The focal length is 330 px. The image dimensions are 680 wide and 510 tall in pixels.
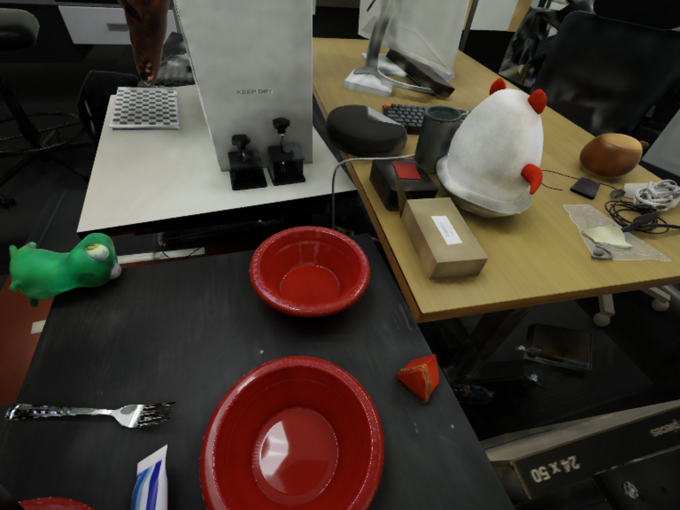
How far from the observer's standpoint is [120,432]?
358 millimetres

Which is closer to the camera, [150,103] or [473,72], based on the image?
[150,103]

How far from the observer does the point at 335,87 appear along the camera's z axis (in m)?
1.08

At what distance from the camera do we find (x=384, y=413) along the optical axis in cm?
39.4

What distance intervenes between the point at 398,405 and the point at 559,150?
85.0 centimetres

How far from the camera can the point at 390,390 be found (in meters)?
0.41

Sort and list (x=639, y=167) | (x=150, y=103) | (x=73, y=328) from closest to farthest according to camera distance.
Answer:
(x=73, y=328) → (x=639, y=167) → (x=150, y=103)

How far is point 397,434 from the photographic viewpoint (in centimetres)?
37.9

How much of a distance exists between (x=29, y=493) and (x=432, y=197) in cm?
66.1

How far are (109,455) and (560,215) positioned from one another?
816 millimetres

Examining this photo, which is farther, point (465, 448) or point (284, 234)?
point (284, 234)

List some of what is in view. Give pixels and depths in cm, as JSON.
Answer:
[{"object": "white plush", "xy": [506, 135], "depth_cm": 53.2}, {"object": "small cardboard box", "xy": [443, 227], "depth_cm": 54.2}, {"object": "checkered board", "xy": [140, 103], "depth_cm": 112.7}, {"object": "red bowl", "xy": [314, 271], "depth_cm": 54.3}]

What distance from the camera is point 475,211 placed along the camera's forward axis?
62.7cm

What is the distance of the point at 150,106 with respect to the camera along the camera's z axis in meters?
1.11

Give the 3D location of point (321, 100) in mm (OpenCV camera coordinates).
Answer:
(-55, -468, 994)

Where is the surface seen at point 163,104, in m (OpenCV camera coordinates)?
(-0.609, -0.517, 1.132)

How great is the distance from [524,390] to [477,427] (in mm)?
248

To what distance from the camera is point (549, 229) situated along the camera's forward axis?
24.88 inches
